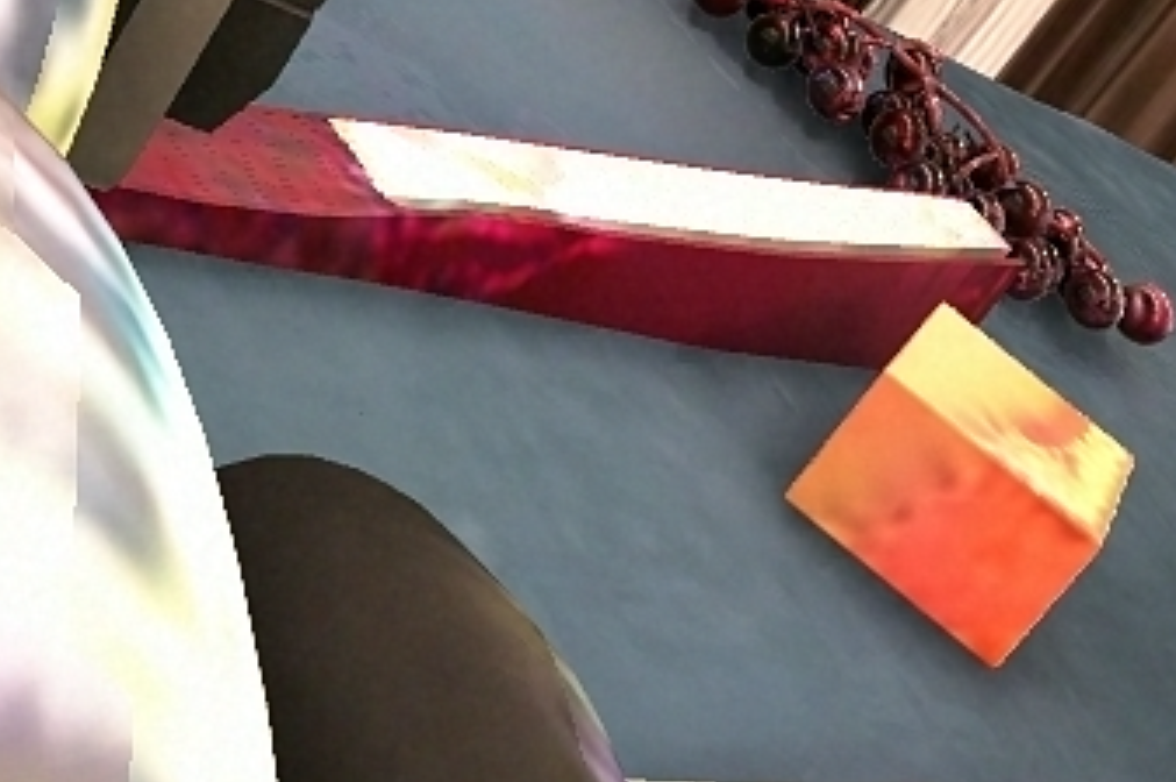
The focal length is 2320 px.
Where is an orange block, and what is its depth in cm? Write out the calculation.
Location: (978, 473)
Edges: (862, 398), (1077, 575)
Apparent size = √((1077 - 862)² + (575 - 398)²) = 278 px
Physical size ≈ 5.6 cm
Depth = focal length × physical size / apparent size = 2320 × 5.6 / 278 = 46.7 cm
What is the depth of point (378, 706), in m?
0.146
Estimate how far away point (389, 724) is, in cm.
14.5
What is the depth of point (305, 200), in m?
0.423
